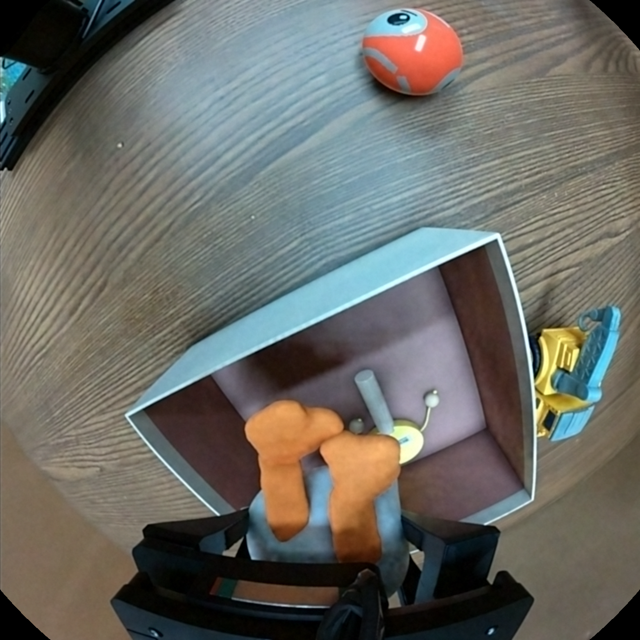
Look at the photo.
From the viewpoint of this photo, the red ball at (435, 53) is 93 millimetres away.
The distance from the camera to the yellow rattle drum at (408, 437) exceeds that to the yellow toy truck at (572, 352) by 75 millimetres.
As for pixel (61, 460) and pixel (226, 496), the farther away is pixel (61, 460).
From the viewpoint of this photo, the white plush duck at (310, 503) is 98 millimetres away.
